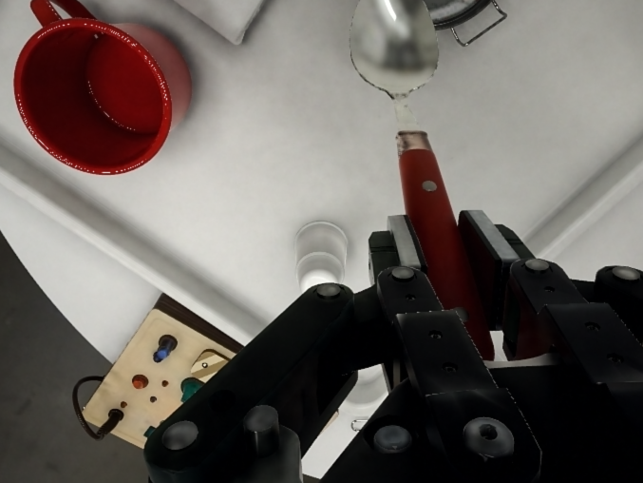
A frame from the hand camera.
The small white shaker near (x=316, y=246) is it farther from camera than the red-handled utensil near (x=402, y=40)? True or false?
true
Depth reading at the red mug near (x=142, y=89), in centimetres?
37.9 centimeters
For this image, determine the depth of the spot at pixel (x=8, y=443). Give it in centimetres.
155.2 centimeters
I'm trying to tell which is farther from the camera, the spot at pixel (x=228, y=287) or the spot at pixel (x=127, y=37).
the spot at pixel (x=228, y=287)
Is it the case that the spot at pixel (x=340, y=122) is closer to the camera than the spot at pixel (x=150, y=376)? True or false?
true
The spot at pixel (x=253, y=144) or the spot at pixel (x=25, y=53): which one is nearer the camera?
the spot at pixel (x=25, y=53)
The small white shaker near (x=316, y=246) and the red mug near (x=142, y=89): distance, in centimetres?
17.2 centimeters
